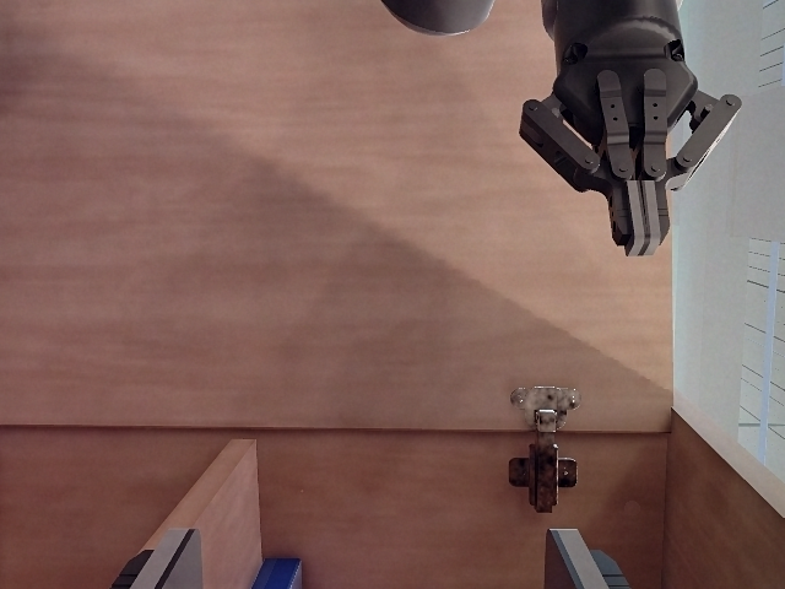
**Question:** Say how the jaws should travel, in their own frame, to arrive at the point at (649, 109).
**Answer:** 15.0 centimeters right; 13.4 centimeters up; 23.8 centimeters forward.

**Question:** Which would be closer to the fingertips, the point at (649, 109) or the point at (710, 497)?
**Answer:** The point at (649, 109).

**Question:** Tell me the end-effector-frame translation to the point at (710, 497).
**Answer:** 25.1 centimeters right; 14.8 centimeters down; 33.8 centimeters forward.

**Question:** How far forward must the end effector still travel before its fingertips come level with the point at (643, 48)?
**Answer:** 26.3 centimeters.

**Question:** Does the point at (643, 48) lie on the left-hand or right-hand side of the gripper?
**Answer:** Right.

